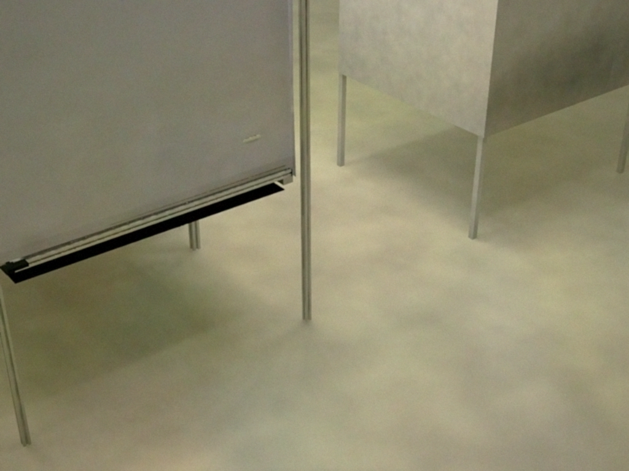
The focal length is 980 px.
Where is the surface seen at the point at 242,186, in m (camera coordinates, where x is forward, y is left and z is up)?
(3.761, 0.274, 0.189)

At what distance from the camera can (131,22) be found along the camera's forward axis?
10.473 feet

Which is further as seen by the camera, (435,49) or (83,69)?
(435,49)

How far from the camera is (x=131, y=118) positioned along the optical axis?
3.34 meters

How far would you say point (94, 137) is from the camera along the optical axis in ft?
10.75

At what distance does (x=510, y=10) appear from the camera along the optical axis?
434.4 centimetres

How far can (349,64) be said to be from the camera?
5214mm

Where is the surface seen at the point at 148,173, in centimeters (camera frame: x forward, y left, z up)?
(347.5, 58.7, 22.0)

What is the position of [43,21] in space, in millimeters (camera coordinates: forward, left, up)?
(2997, 827, 655)

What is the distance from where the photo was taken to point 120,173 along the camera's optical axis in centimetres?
340.1

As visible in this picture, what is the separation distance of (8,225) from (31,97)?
0.44 metres

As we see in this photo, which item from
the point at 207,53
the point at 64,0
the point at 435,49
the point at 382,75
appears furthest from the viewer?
the point at 382,75

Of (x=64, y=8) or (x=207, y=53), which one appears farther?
(x=207, y=53)

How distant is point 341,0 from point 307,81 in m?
1.55

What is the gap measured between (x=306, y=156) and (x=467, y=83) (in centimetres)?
109.5

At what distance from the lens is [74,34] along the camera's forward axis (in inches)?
121.31

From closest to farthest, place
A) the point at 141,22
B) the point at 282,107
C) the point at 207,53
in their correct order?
the point at 141,22 < the point at 207,53 < the point at 282,107

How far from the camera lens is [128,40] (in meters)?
3.21

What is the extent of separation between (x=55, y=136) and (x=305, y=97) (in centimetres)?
98.7

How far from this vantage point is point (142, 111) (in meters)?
3.36

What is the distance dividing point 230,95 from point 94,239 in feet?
2.33

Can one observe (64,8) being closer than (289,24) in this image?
Yes

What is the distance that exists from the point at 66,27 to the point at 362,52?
90.83 inches
